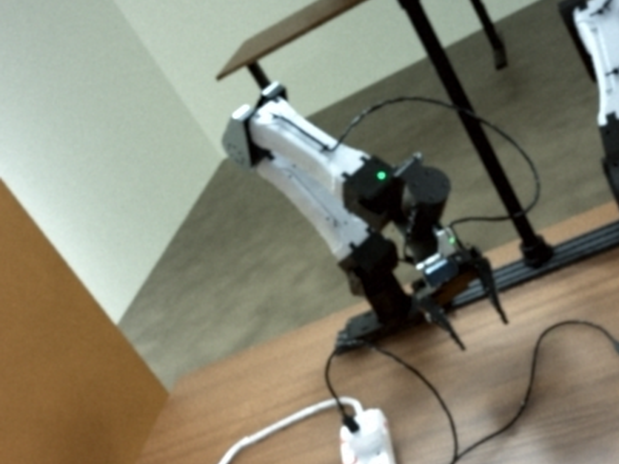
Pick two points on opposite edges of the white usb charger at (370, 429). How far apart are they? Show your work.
Real size ≈ 5.6 cm
Edges: (346, 442), (384, 423)
Apparent size = √((384 - 346)² + (442 - 423)²) = 42 px
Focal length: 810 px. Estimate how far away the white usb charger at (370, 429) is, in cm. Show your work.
Depth = focal length · real size / apparent size = 810 · 5.6 / 42 = 108.0 cm
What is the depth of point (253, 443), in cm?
128.5
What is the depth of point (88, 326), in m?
1.447
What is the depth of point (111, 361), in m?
1.468
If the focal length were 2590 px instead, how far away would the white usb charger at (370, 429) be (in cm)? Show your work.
Depth = focal length · real size / apparent size = 2590 · 5.6 / 42 = 345.3 cm
